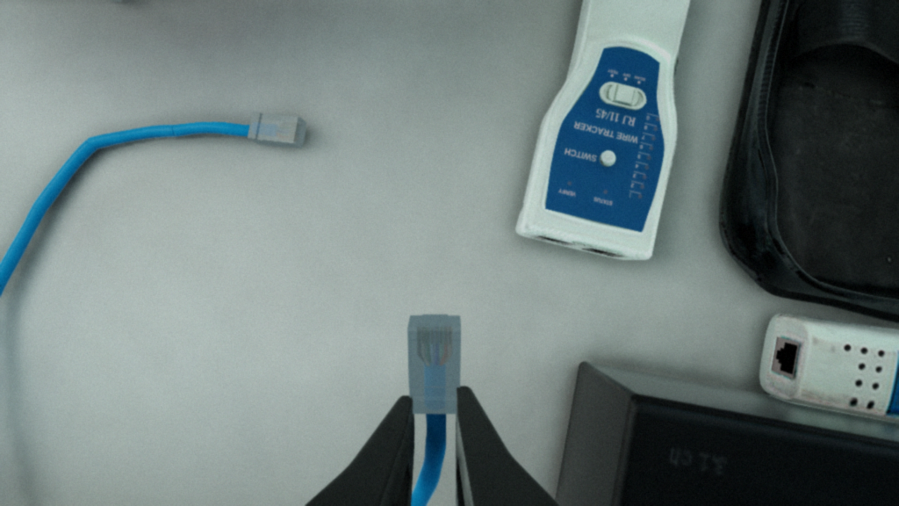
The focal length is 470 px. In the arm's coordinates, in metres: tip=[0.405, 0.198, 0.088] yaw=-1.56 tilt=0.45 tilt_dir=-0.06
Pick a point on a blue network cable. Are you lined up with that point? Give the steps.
Blue network cable: at (42, 207)
Where the gripper would land: (435, 406)
Offset right in the picture ≈ -0.166 m
Offset up in the picture ≈ 0.057 m
Picture right, in the arm's axes = (cos(yaw), sin(yaw)) = (cos(-1.56), sin(-1.56)) = (0.011, -1.000)
Picture up, in the arm's axes = (-sin(yaw), cos(yaw)) = (1.000, 0.011)
Move = offset right × picture right + offset up × picture up = -0.166 × (0.011, -1.000) + 0.057 × (1.000, 0.011) = (0.055, 0.167) m
Goal = tip + move = (0.405, 0.198) + (0.055, 0.167) = (0.460, 0.365) m
Distance to move = √(0.055² + 0.167²) = 0.176 m
Lined up (within 0.02 m)? 0.176 ≥ 0.02, so no
